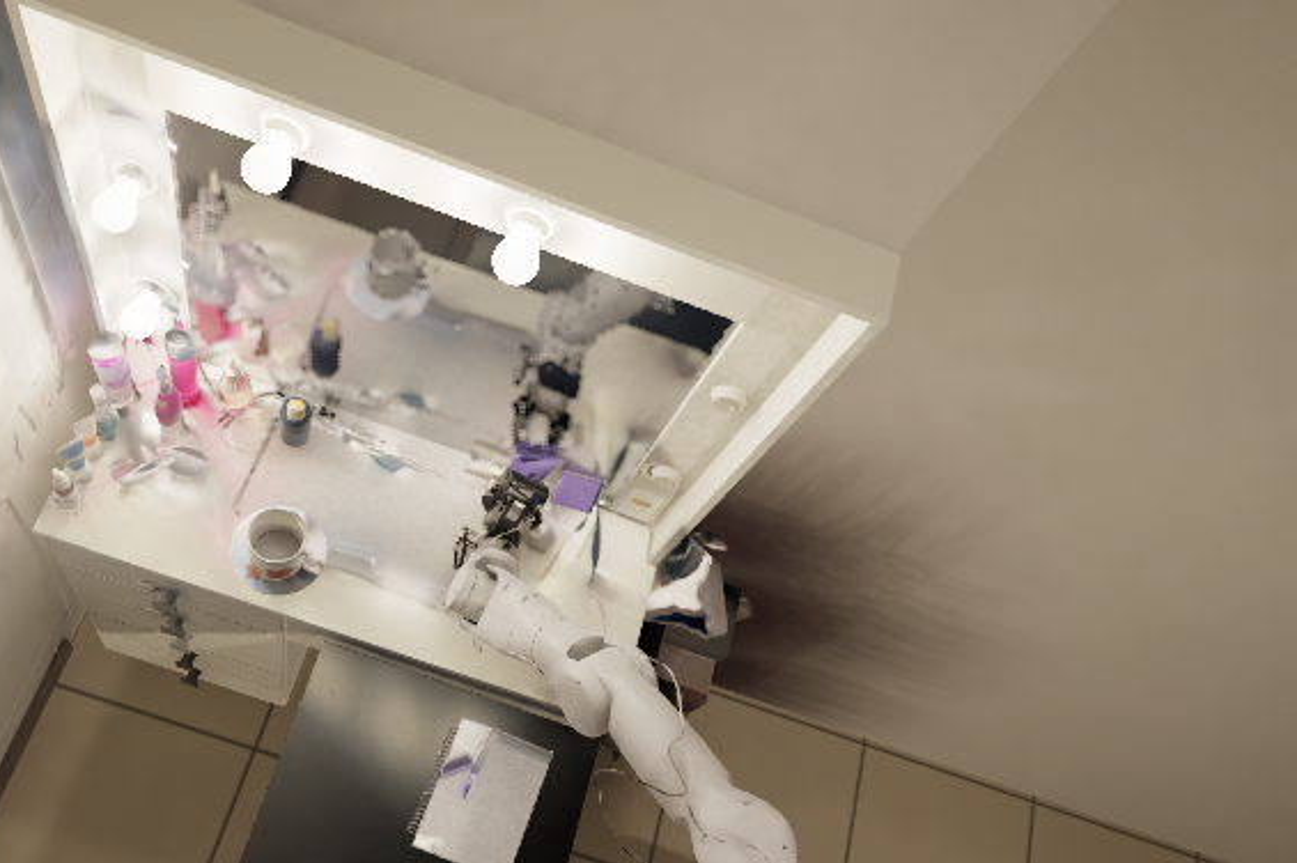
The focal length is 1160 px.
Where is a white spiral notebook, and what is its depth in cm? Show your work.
Position in the image: (490, 760)
Edge pixels: (453, 862), (505, 732)
Size in pixels = √((505 - 453)² + (862 - 732)²) = 140 px
Real size ≈ 20.8 cm
Distance from the camera = focal length × real size / size in pixels = 1160 × 20.8 / 140 = 172.3 cm
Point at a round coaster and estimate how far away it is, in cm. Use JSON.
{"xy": [304, 581], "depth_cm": 183.9}
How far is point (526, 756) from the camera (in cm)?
181.3
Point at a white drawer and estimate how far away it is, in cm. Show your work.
Position in the image: (102, 609)
Edge pixels: (82, 607), (284, 668)
Size in pixels = √((284 - 82)² + (668 - 607)²) = 211 px
Real size ≈ 39.7 cm
Distance from the camera = focal length × real size / size in pixels = 1160 × 39.7 / 211 = 218.3 cm
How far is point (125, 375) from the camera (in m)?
1.80
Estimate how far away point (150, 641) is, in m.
2.27
